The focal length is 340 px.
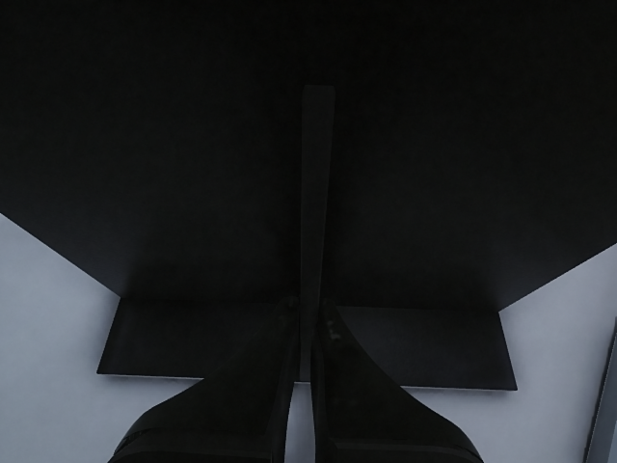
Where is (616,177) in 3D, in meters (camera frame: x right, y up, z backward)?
(0.059, 0.011, -0.065)

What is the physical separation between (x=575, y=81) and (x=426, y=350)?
10.9 cm

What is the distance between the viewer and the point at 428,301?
132 mm

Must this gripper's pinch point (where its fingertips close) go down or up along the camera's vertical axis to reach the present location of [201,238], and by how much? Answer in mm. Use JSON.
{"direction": "up", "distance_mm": 29}

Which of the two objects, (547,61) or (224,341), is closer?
(547,61)

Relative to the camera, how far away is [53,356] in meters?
0.14

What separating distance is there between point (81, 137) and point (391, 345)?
0.12 meters

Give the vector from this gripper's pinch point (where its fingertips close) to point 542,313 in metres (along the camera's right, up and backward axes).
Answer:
(0.103, -0.005, -0.026)

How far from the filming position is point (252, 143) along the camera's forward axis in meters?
0.06

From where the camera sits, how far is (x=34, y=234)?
0.10m

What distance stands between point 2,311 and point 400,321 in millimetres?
170

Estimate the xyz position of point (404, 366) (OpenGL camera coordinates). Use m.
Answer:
(0.037, -0.052, -0.130)

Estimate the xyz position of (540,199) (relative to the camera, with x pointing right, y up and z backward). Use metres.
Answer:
(0.050, 0.007, -0.072)

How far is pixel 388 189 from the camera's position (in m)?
0.07

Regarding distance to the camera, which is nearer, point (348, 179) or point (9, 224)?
point (348, 179)

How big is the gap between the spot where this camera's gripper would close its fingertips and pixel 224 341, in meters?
0.04

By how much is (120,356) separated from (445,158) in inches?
5.28

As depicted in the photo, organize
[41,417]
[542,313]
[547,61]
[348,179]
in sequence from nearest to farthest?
[547,61], [348,179], [41,417], [542,313]

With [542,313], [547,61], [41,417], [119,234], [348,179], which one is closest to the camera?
[547,61]

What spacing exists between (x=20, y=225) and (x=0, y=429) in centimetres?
9.0

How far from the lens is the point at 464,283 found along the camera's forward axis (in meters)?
0.12

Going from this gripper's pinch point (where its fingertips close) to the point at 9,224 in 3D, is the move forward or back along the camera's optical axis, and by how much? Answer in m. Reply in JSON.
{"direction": "forward", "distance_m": 0.043}

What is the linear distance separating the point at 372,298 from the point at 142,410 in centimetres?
9.7

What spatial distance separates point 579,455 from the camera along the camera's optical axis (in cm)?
12.4

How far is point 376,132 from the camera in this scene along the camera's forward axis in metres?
0.06

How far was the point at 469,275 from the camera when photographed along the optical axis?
0.11 m

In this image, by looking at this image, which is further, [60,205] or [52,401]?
[52,401]
